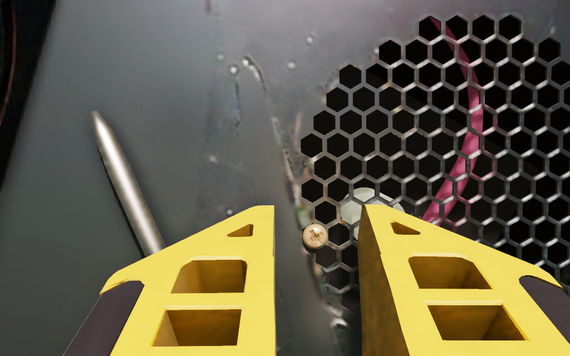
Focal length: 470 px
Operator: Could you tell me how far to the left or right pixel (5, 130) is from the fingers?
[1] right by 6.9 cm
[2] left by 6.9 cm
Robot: 2
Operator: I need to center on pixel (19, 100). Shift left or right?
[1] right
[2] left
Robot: 2
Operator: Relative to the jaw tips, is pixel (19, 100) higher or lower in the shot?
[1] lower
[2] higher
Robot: 2
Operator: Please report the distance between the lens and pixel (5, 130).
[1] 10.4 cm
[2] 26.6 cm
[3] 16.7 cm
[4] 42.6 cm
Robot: 1
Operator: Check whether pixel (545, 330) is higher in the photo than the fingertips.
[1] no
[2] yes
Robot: 1
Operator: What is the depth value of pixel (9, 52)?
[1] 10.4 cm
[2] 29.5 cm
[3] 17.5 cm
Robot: 1
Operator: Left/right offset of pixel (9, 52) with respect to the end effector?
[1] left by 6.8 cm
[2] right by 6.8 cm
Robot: 1
